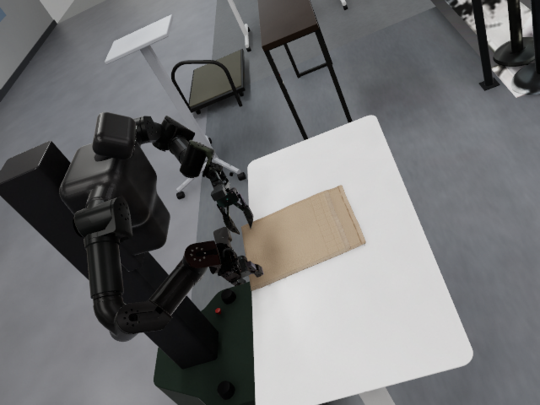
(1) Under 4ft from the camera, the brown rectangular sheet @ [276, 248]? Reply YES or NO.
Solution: NO
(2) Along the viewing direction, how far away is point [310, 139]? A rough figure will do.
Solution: Along the camera's viewing axis, point [310, 139] is 7ft out.
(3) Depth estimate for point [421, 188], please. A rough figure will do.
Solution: The camera is separated from point [421, 188] by 9ft.
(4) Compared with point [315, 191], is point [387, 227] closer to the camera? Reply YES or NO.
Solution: YES
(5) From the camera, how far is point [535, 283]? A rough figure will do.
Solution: Point [535, 283] appears at a camera distance of 7ft.
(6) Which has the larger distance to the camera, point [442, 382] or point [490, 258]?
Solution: Comparing how far point [442, 382] and point [490, 258] are from the camera, the farther is point [490, 258].
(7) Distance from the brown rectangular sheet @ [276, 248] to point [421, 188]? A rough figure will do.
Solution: Straight-line distance, point [421, 188] to the brown rectangular sheet @ [276, 248]: 4ft.
